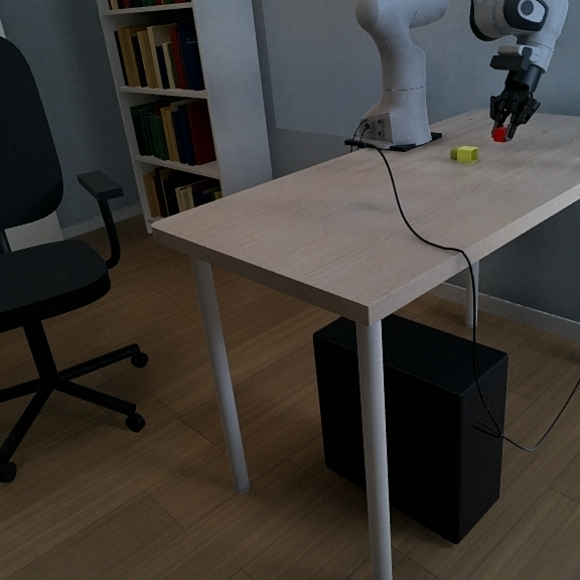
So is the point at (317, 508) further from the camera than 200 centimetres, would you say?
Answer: No
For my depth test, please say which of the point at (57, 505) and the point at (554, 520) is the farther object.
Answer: The point at (57, 505)
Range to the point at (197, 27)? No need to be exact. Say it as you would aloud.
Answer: Two hundred forty-four centimetres
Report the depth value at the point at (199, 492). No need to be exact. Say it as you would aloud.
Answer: One hundred sixty centimetres
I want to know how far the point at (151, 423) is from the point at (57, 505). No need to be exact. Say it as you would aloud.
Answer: Thirty-six centimetres
